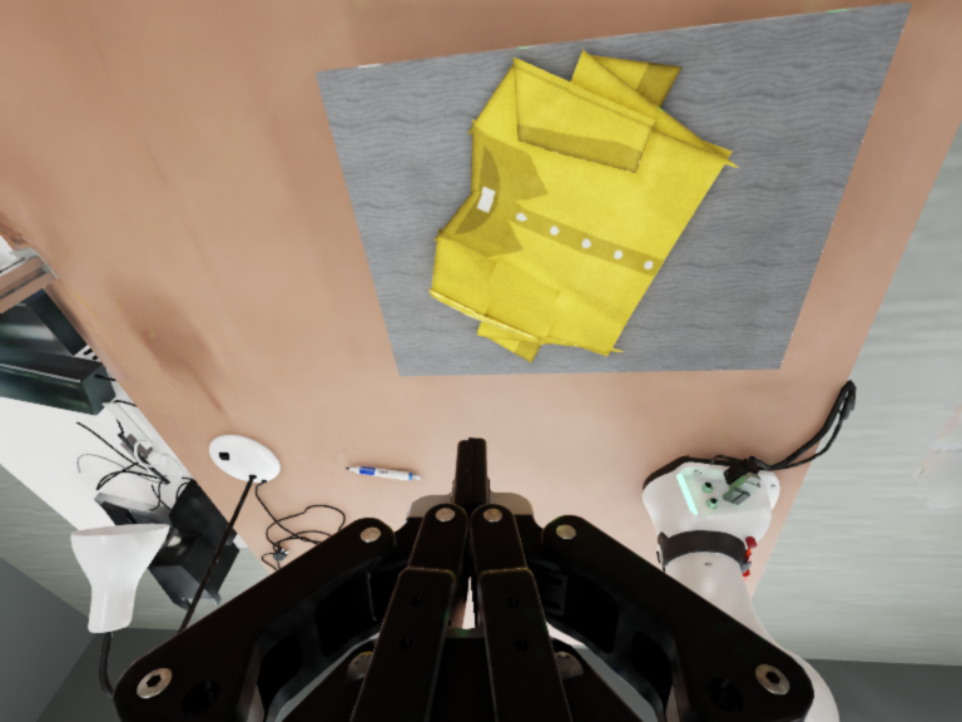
measured fingertip distance to the yellow shirt at pixel (517, 248):
0.368 meters
TCP approach distance the spot at (479, 298):
0.353 meters
sideways and up-down end effector shift to the spot at (680, 182):
0.192 meters to the right, 0.082 meters up
gripper-frame in-plane fingertip move to the spot at (656, 237):
0.183 meters to the right, 0.029 meters up
the spot at (656, 237) offset from the jaw tips along pointing direction:
0.351 meters
